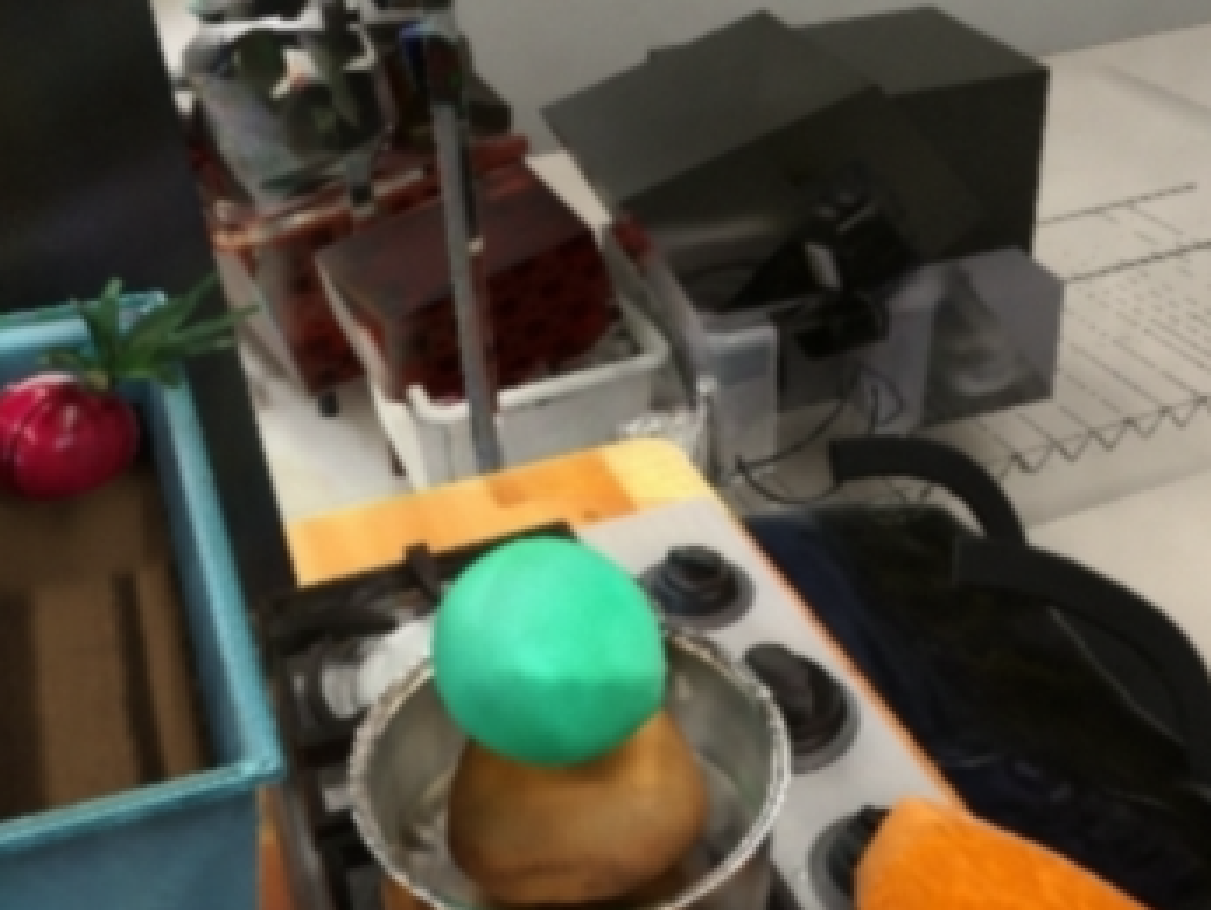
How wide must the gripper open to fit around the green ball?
63 mm.
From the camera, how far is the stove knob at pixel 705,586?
601 mm.
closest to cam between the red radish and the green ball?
The green ball.
